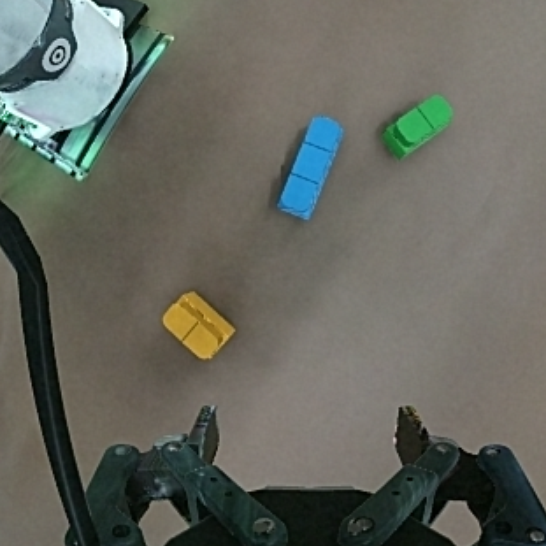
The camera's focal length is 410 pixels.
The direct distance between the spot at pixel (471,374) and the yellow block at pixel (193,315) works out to 31 centimetres.
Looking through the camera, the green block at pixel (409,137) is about 35 centimetres away.
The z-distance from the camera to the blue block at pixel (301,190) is 36 centimetres.
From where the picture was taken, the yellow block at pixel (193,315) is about 38 centimetres away.
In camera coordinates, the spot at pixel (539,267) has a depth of 39 centimetres.
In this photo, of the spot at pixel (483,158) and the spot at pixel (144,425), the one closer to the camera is the spot at pixel (483,158).
